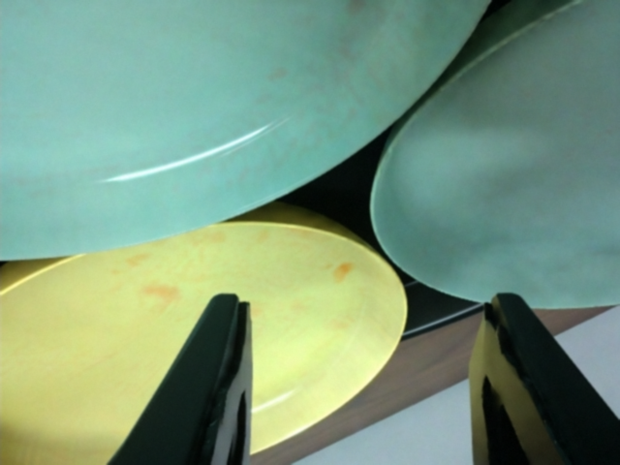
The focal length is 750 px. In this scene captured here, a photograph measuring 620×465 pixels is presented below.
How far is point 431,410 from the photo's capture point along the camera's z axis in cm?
58.1

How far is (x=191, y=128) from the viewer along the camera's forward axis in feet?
0.67

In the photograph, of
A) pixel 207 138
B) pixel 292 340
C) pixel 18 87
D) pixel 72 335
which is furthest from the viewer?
pixel 292 340

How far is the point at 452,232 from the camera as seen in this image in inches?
11.40

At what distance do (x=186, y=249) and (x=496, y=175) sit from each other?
4.35 inches

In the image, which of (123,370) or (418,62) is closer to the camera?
(418,62)

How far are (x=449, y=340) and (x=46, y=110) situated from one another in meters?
0.33

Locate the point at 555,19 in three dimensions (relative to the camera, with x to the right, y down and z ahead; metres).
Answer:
(0.065, -0.056, 0.196)

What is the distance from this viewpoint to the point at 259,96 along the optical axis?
198 millimetres

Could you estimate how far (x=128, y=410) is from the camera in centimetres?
33.3

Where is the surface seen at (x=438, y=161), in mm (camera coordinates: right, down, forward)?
(43, -24, 249)

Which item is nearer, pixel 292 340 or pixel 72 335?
pixel 72 335

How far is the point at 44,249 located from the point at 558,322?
1.209 feet

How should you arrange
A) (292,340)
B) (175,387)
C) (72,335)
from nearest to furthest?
(175,387) → (72,335) → (292,340)

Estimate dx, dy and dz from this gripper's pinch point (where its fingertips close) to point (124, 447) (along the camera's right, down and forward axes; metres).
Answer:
(-0.025, 0.008, -0.034)

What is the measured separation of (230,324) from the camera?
0.09m

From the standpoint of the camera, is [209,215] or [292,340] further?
[292,340]

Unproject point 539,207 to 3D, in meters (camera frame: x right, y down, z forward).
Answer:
(0.085, -0.009, 0.278)

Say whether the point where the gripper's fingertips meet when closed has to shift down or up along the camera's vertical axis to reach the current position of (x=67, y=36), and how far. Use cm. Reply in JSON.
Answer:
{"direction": "up", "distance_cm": 5.6}

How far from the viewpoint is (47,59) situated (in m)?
0.17

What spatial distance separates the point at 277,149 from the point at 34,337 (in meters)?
0.13

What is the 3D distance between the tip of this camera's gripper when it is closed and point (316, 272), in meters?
0.19

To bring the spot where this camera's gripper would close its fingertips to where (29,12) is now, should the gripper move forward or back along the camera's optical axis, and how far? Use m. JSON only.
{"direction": "forward", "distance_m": 0.050}

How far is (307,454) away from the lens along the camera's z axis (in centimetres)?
66.8

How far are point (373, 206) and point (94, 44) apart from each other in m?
0.10

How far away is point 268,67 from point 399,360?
319mm

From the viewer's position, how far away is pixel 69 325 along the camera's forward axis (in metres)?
0.27
